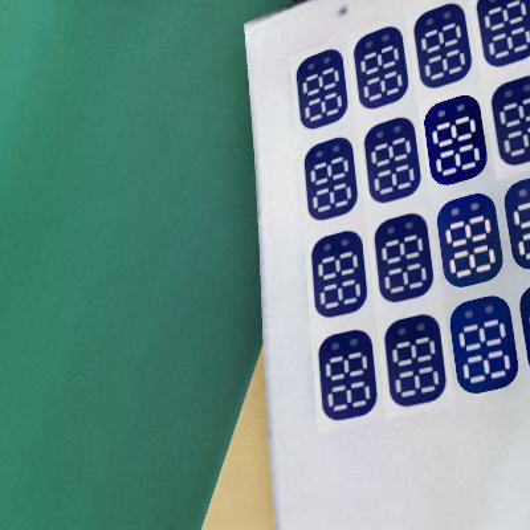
The estimated depth of the dark blue label at (x=484, y=345) from the camera is thirty centimetres.
Physically, the dark blue label at (x=484, y=345) is about two centimetres in length.
